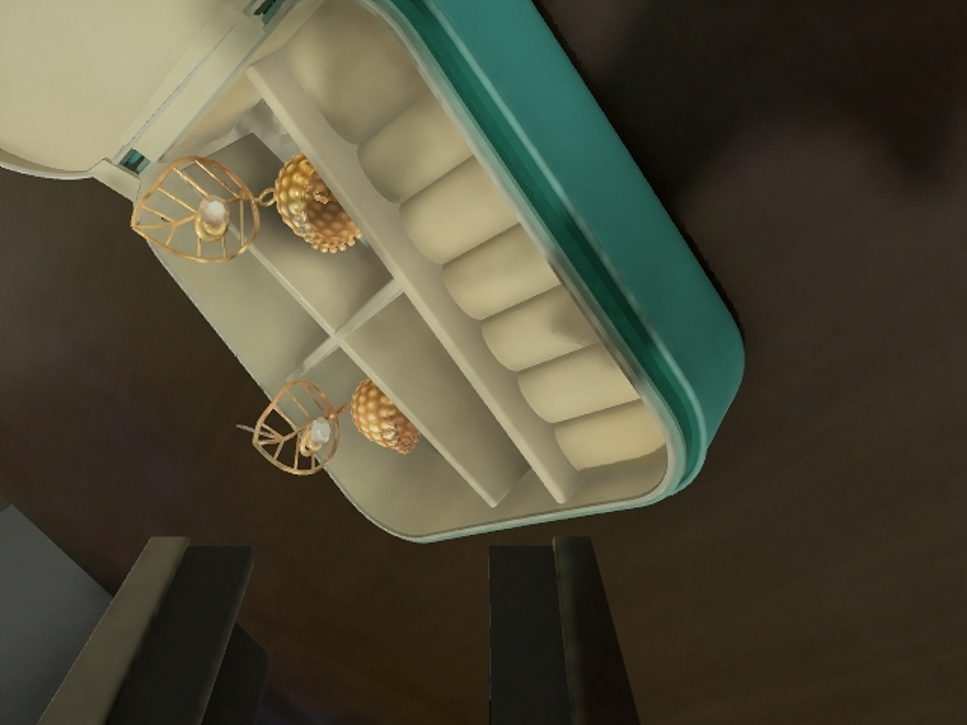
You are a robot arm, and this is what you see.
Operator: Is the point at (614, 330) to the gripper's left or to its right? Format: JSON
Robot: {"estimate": "right"}
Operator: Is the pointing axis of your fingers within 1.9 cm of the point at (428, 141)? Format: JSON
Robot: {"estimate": false}
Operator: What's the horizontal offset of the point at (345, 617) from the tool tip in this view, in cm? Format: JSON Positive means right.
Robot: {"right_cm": -3.4}
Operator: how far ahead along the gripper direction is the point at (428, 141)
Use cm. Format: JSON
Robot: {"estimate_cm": 5.5}
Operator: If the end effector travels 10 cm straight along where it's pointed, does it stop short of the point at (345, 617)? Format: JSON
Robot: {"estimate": true}
